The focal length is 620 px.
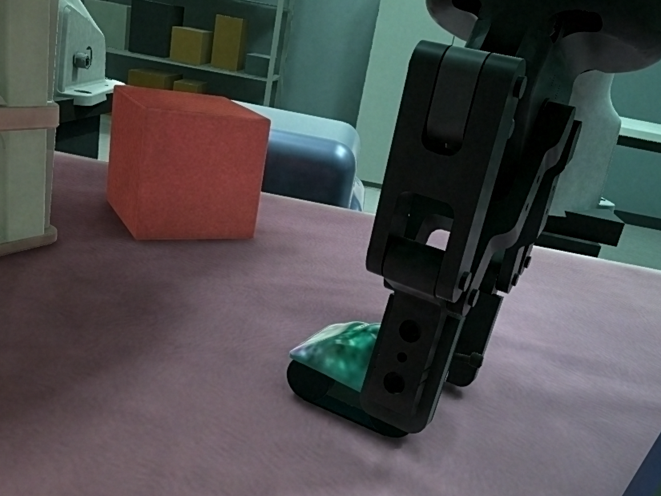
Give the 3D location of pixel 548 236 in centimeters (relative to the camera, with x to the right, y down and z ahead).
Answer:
(17.8, -0.9, 51.1)

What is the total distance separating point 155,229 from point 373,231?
0.203 meters

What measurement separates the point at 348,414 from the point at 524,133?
0.107 meters

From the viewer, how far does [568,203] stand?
0.514 m

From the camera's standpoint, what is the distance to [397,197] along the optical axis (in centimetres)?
15.3

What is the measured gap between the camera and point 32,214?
0.949 ft

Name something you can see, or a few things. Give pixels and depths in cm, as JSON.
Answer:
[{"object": "red cube", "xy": [160, 184], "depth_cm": 32.4}]

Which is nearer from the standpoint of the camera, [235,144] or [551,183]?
[551,183]

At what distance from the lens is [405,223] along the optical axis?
0.165 metres

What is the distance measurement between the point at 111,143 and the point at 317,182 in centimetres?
30.9

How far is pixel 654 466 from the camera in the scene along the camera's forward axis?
0.559 ft

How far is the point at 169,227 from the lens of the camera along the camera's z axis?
0.336 m

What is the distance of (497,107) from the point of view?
0.451ft

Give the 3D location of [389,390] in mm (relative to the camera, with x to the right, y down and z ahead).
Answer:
(17, 41, 179)

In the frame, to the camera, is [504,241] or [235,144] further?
[235,144]

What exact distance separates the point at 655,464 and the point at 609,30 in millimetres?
118

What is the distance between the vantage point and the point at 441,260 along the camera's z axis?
0.153 m

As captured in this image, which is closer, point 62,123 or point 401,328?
point 401,328
